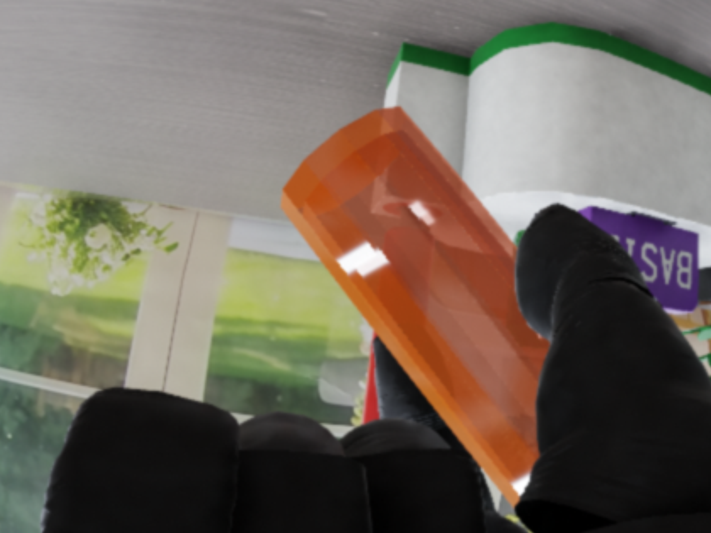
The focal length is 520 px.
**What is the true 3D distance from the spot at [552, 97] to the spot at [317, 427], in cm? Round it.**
13 cm.

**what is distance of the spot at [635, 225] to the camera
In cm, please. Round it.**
16 cm.

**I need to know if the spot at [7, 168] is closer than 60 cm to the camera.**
Yes.

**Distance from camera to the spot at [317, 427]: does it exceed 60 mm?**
Yes.

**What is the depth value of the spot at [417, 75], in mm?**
189 mm.

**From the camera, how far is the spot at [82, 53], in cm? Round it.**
22 cm.

